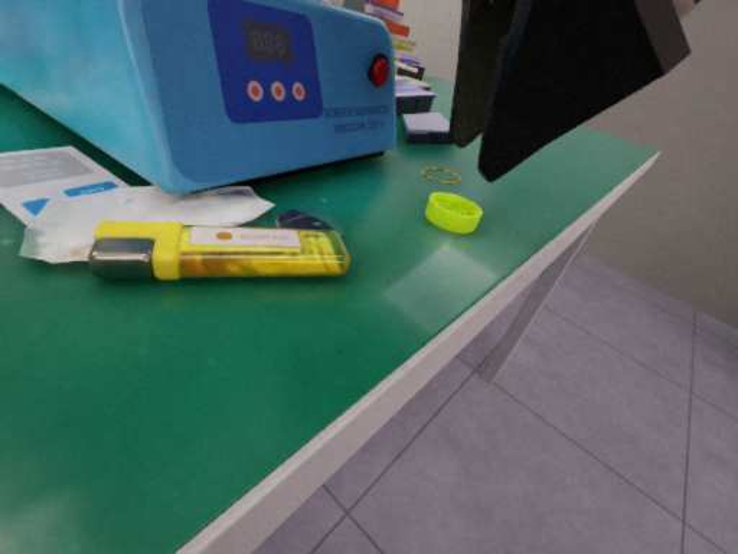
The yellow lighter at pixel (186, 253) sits 0.120 m from the camera.
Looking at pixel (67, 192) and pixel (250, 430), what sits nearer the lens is pixel (250, 430).
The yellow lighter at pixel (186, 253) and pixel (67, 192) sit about 0.076 m from each other.
